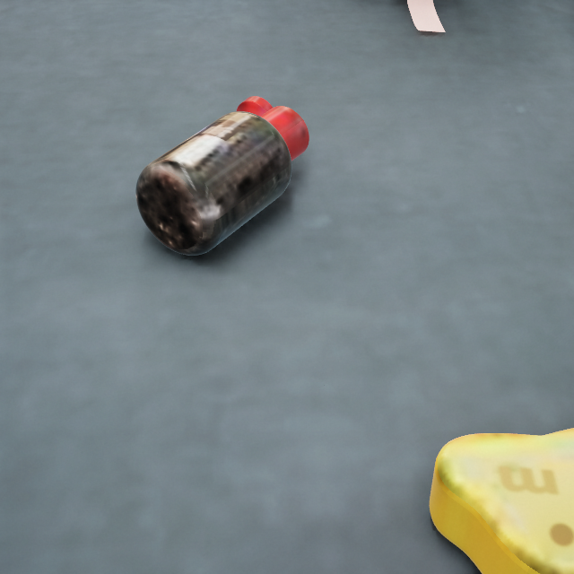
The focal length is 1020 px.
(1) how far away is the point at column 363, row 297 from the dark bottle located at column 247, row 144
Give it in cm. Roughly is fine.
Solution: 9 cm.
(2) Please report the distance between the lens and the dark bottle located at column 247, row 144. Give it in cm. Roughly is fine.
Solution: 49 cm.
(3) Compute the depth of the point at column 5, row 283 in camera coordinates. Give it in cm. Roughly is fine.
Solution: 48 cm.
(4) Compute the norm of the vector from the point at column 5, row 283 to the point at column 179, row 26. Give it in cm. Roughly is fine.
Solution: 29 cm.
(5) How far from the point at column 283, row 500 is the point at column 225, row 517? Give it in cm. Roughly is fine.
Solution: 2 cm.
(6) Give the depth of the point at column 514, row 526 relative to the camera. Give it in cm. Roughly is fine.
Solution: 34 cm.
